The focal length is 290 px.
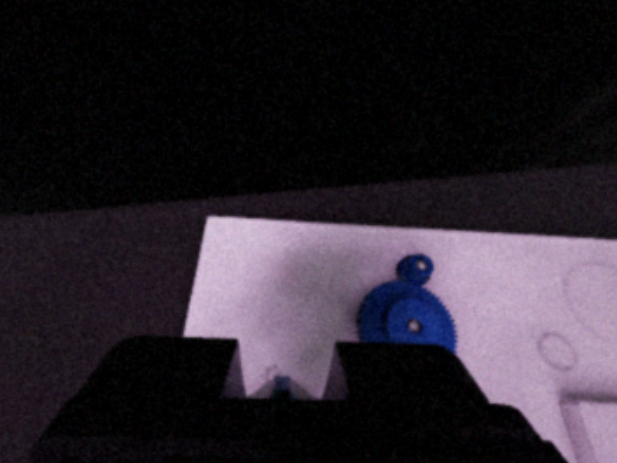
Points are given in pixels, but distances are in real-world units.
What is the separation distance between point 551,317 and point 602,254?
7.6cm

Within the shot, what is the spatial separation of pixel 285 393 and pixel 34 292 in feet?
0.626

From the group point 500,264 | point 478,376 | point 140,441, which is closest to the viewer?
point 140,441

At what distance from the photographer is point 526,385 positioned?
191 millimetres

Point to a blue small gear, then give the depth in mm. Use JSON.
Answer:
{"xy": [408, 271], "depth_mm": 202}

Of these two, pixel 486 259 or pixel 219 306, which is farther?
pixel 486 259

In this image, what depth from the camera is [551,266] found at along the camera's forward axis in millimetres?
230

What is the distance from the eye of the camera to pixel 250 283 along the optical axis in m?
0.201

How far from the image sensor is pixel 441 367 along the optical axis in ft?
0.147

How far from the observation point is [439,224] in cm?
24.5

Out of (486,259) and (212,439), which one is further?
(486,259)

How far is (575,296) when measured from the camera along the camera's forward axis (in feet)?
0.725

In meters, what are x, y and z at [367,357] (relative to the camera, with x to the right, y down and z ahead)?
(0.009, 0.019, 0.046)

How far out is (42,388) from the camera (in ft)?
0.546

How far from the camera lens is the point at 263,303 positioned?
0.196m

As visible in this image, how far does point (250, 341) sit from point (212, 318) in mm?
30

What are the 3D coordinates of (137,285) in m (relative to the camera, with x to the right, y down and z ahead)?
(-0.123, 0.039, 0.199)

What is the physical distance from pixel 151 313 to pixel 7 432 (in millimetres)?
94
